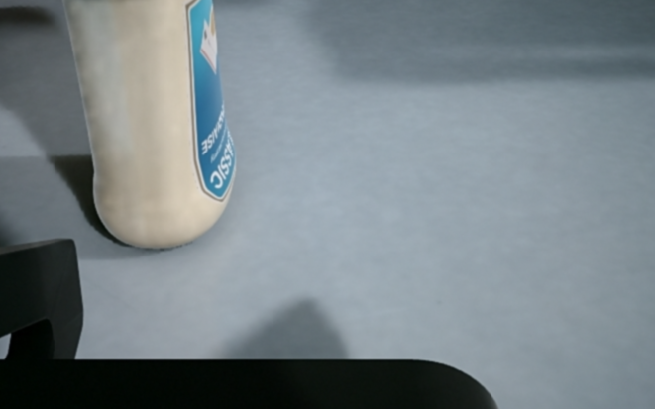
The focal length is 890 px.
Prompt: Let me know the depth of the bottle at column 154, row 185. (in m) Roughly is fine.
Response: 0.26 metres

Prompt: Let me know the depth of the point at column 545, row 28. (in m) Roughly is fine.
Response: 0.41 metres

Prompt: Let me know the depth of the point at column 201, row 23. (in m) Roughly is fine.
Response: 0.25 metres

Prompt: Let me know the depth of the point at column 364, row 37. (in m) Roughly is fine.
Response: 0.41 metres

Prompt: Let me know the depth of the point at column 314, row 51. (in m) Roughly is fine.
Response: 0.40 metres

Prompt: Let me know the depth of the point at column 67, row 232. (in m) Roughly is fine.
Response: 0.29 metres

